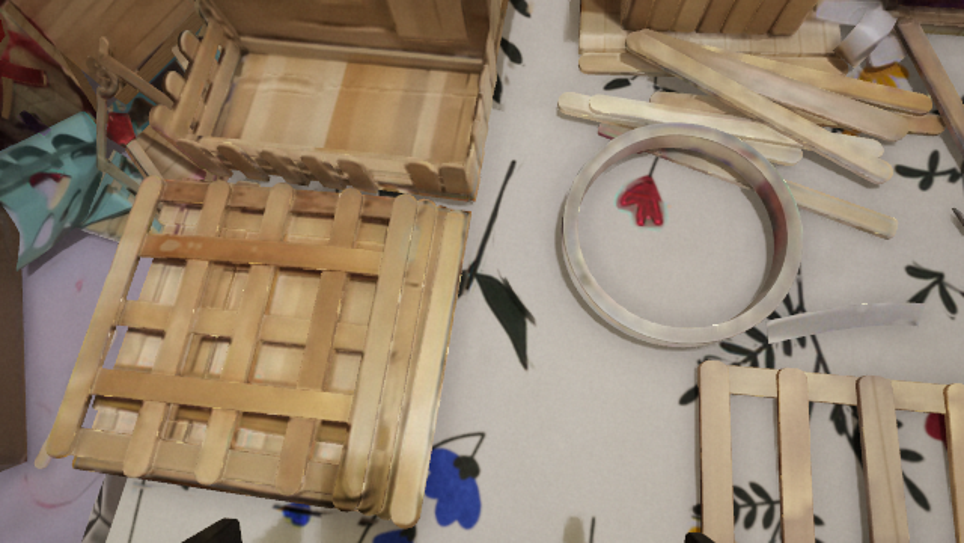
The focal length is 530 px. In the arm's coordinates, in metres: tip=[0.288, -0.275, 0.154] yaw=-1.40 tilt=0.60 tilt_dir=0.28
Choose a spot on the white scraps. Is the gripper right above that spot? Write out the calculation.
White scraps: pixel (868, 17)
Going straight down, the gripper lands at: (486, 501)
Gap right in the image ≈ 0.144 m
Gap up in the image ≈ 0.179 m
Image right, in the arm's axes = (cos(yaw), sin(yaw)) = (cos(-1.40), sin(-1.40)) = (0.170, -0.985)
Image up, in the arm's axes = (-sin(yaw), cos(yaw)) = (0.985, 0.170)
Move = gap right × image right + gap up × image up = 0.144 × (0.170, -0.985) + 0.179 × (0.985, 0.170) = (0.201, -0.111) m
New position = tip + move = (0.288, -0.275) + (0.201, -0.111) = (0.489, -0.386) m
Length of the move = √(0.201² + (-0.111)²) = 0.230 m
Lined up (within 0.02 m)? 0.230 ≥ 0.02, so no
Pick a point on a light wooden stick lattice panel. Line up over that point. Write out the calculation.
Light wooden stick lattice panel: pixel (714, 447)
Going straight down, the gripper lands at: (486, 501)
Gap right in the image ≈ 0.073 m
Gap up in the image ≈ 0.019 m
Image right, in the arm's axes = (cos(yaw), sin(yaw)) = (cos(-1.40), sin(-1.40)) = (0.170, -0.985)
Image up, in the arm's axes = (-sin(yaw), cos(yaw)) = (0.985, 0.170)
Move = gap right × image right + gap up × image up = 0.073 × (0.170, -0.985) + 0.019 × (0.985, 0.170) = (0.031, -0.069) m
New position = tip + move = (0.288, -0.275) + (0.031, -0.069) = (0.319, -0.344) m
Length of the move = √(0.031² + (-0.069)²) = 0.076 m
Lined up before moving (within 0.02 m)? 0.076 ≥ 0.02, so no
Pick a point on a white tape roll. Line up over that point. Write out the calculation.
White tape roll: pixel (779, 210)
Going straight down, the gripper lands at: (486, 501)
Gap right in the image ≈ 0.100 m
Gap up in the image ≈ 0.098 m
Image right, in the arm's axes = (cos(yaw), sin(yaw)) = (cos(-1.40), sin(-1.40)) = (0.170, -0.985)
Image up, in the arm's axes = (-sin(yaw), cos(yaw)) = (0.985, 0.170)
Move = gap right × image right + gap up × image up = 0.100 × (0.170, -0.985) + 0.098 × (0.985, 0.170) = (0.114, -0.082) m
New position = tip + move = (0.288, -0.275) + (0.114, -0.082) = (0.402, -0.357) m
Length of the move = √(0.114² + (-0.082)²) = 0.140 m
Lined up before moving (within 0.02 m)? 0.140 ≥ 0.02, so no
